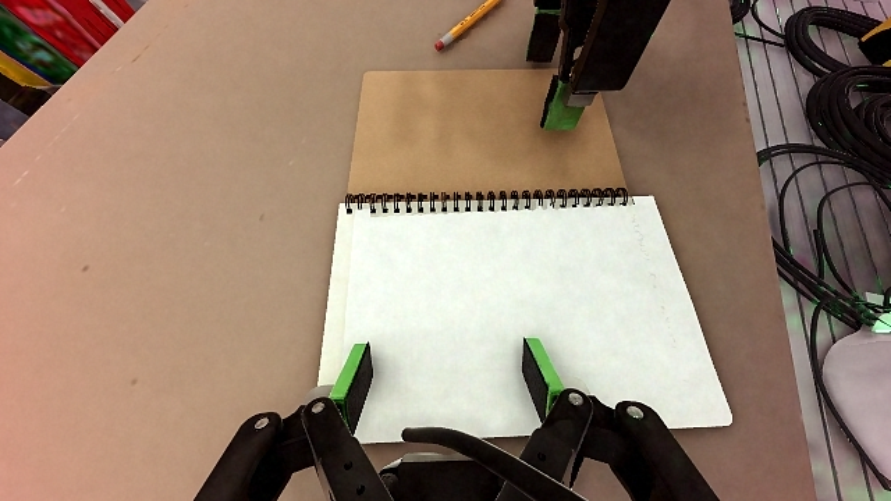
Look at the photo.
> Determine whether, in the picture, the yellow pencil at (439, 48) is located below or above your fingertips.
Above.
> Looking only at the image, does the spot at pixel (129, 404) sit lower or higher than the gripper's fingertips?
Lower.
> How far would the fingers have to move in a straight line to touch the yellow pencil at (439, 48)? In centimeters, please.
About 26.0 centimeters.
